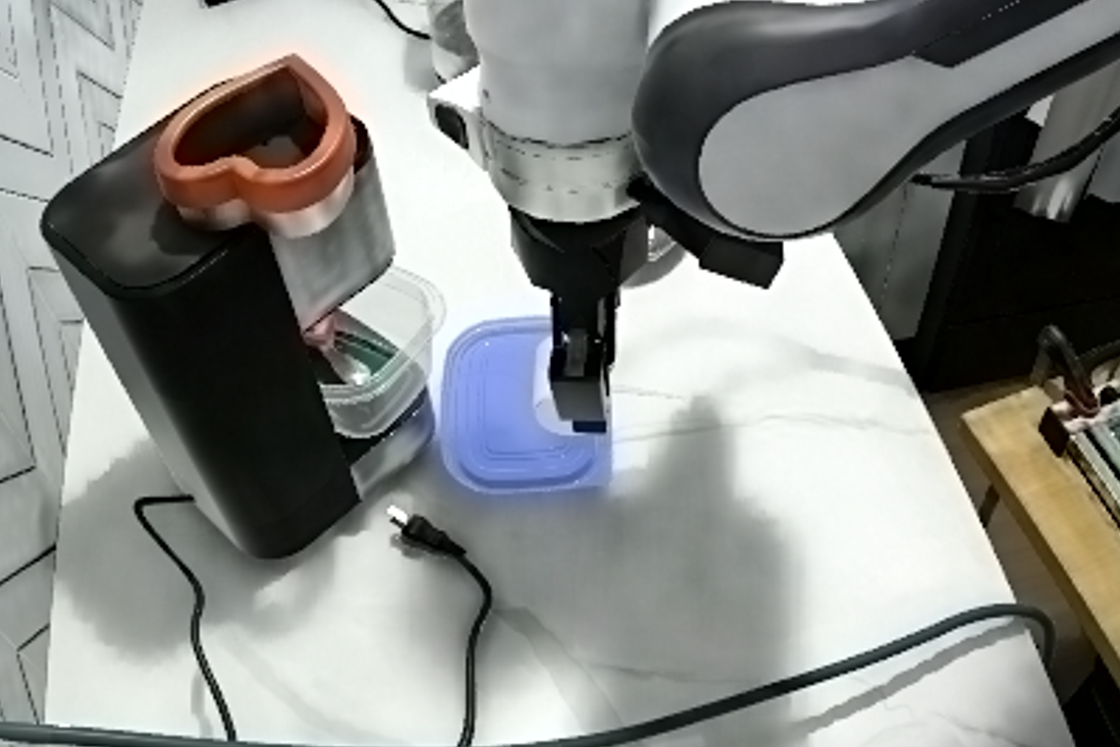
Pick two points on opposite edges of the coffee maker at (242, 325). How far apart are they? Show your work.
Real size ≈ 18.1 cm
Endpoints: (126, 390), (395, 241)
Apparent size = √((395 − 126)² + (390 − 241)²) = 308 px
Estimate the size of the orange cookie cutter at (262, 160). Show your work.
Real size ≈ 9.5 cm
Endpoints: (176, 204), (350, 117)
Apparent size = √((350 − 176)² + (204 − 117)²) = 195 px
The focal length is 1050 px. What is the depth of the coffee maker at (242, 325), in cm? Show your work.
Distance from the camera = focal length × real size ÷ apparent size = 1050 × 18.1 ÷ 308 = 61.7 cm
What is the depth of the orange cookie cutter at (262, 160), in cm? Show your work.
Distance from the camera = focal length × real size ÷ apparent size = 1050 × 9.5 ÷ 195 = 51.2 cm
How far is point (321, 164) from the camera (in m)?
0.467
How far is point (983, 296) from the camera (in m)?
1.593
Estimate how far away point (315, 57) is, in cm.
106.4
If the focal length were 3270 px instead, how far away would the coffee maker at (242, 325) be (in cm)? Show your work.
Distance from the camera = focal length × real size ÷ apparent size = 3270 × 18.1 ÷ 308 = 192.2 cm
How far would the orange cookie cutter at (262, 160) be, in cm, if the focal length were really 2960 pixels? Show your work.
Distance from the camera = focal length × real size ÷ apparent size = 2960 × 9.5 ÷ 195 = 144.2 cm
